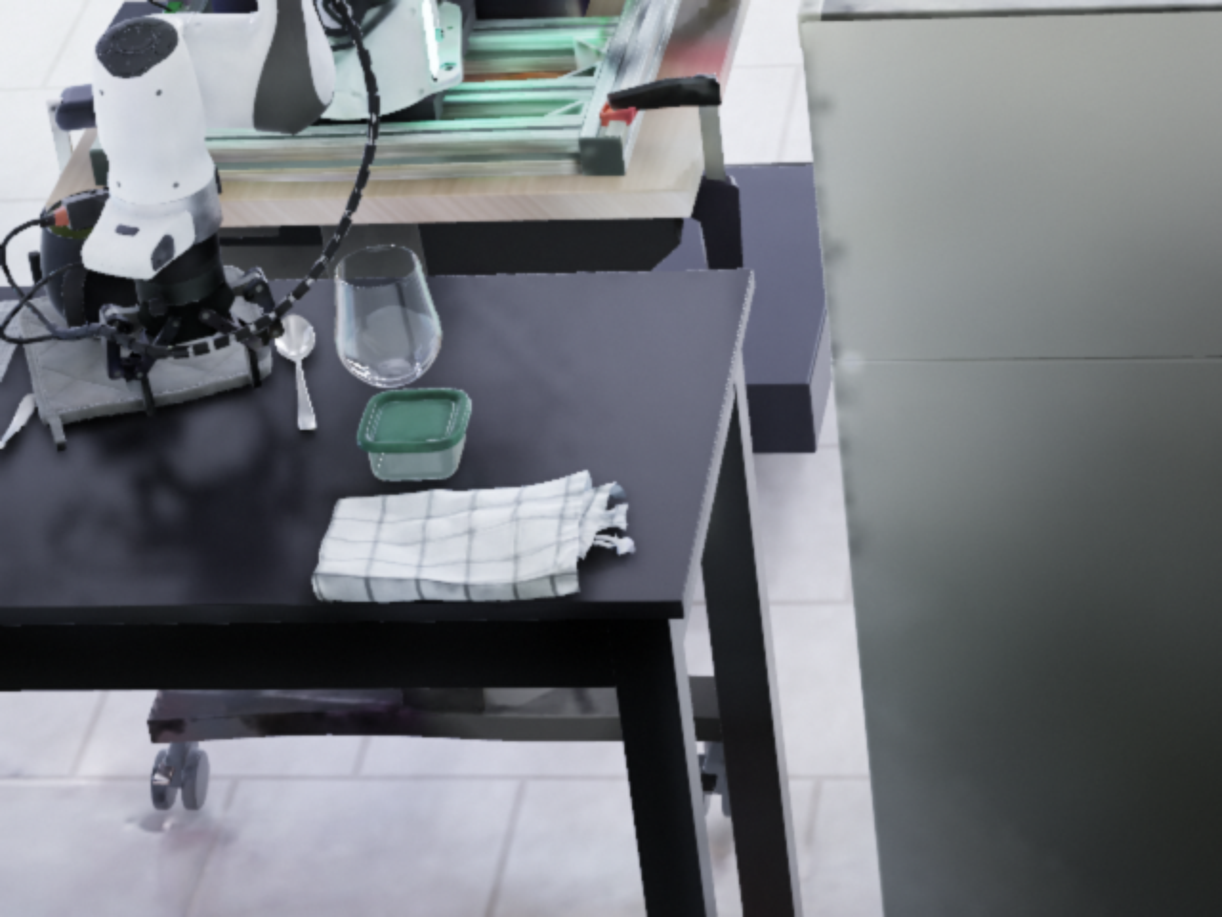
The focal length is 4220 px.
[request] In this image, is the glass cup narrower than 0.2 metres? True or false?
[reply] True
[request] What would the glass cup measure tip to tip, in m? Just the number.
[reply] 0.12
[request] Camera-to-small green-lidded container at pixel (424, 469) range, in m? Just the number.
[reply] 3.45
